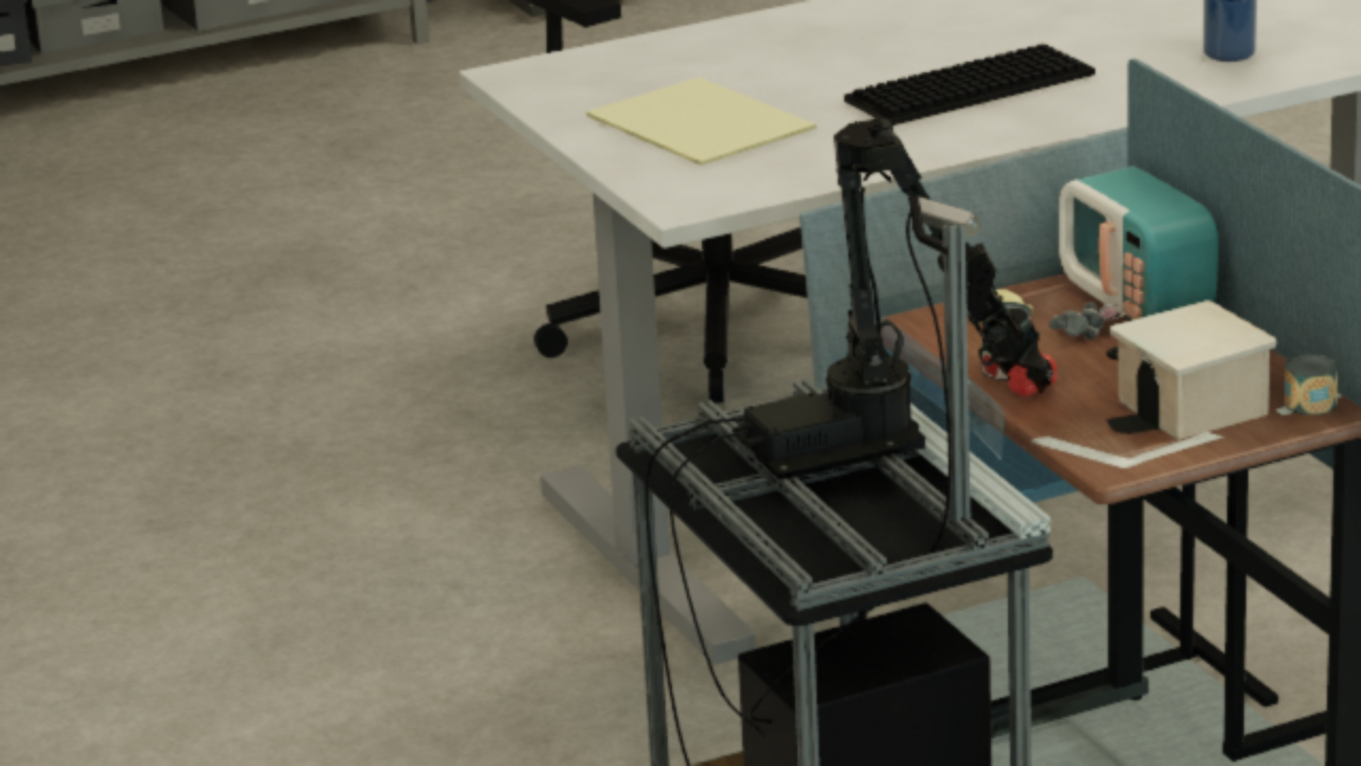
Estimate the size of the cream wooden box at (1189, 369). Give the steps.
Physical size ≈ 18.4 cm
Edge pixels: (1118, 366), (1269, 373)
Size in the image = √((1269 − 1118)² + (373 − 366)²) = 151 px
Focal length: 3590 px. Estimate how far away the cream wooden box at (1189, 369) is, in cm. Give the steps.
Depth = focal length × physical size ÷ size in the image = 3590 × 18.4 ÷ 151 = 437.5 cm
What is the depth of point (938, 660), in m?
4.26
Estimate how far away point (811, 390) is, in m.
4.52
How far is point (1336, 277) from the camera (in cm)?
439.1
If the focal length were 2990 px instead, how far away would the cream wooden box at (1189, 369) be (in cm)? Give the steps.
Depth = focal length × physical size ÷ size in the image = 2990 × 18.4 ÷ 151 = 364.3 cm
